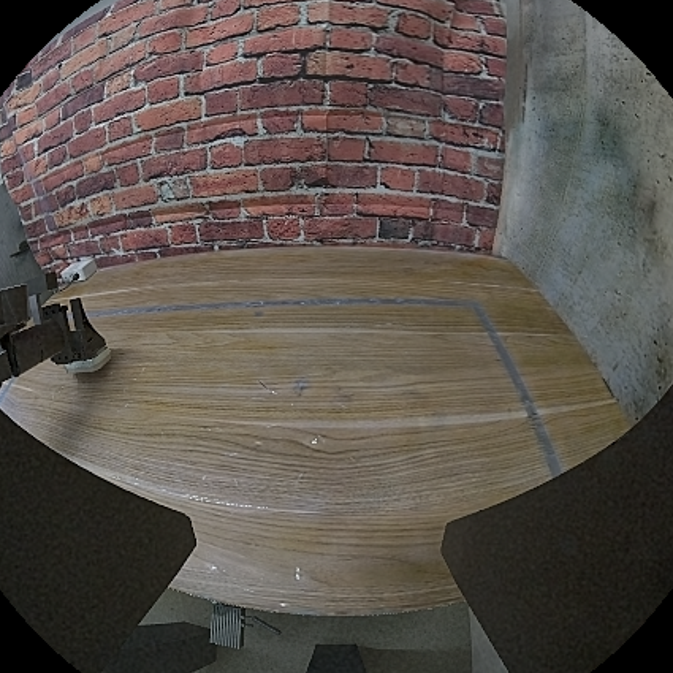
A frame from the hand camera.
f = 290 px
> Kindly provide the distance between point x=374, y=612 and point x=550, y=575. I need it in mm. Digits only.
260
> depth of point x=374, y=612
I need it in mm. Digits only.
173
> Depth to point x=520, y=290, please. I need it in mm. Digits only.
582
> Which would the camera see as farther away: point x=230, y=555 or point x=550, y=575?
point x=230, y=555
> Give an estimate of the distance between point x=520, y=290 and point x=205, y=623. I need it in mm. Digits only.
1477
> Okay, how far behind point x=16, y=306 does point x=48, y=265 sit, in mm? Digits only.
468
